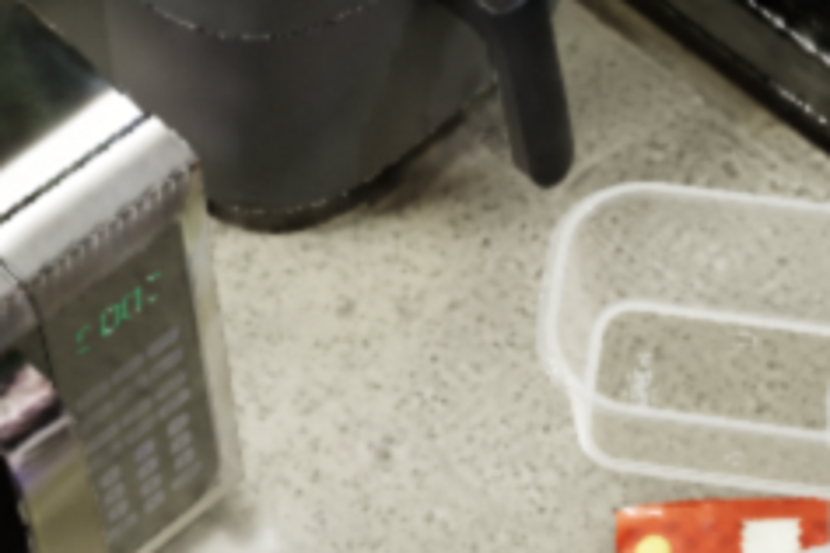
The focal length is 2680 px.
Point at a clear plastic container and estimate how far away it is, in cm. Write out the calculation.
Pixel: (663, 358)
Opposite edges: (734, 486), (772, 196)
Apparent size = √((772 − 734)² + (486 − 196)²) = 292 px
Physical size ≈ 13.8 cm
Distance = focal length × physical size ÷ apparent size = 2680 × 13.8 ÷ 292 = 126.7 cm
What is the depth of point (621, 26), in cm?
146.8
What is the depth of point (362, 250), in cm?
137.8
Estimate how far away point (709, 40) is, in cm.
144.3
